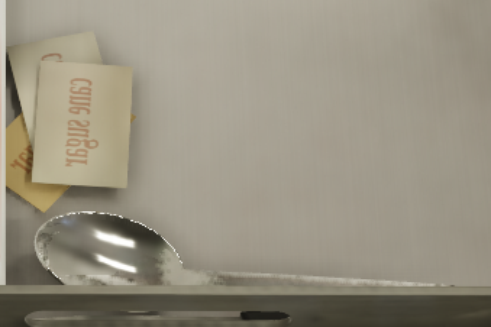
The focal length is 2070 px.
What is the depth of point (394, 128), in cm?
87.8
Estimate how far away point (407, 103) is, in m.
0.885
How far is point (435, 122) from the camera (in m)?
0.880
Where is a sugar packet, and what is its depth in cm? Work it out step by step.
Position in the image: (77, 99)
Endpoints: (36, 121), (130, 127)
Size in pixels = √((130 - 36)² + (127 - 121)²) = 94 px
Physical size ≈ 3.9 cm
Distance from the camera = focal length × physical size / size in pixels = 2070 × 3.9 / 94 = 85.9 cm
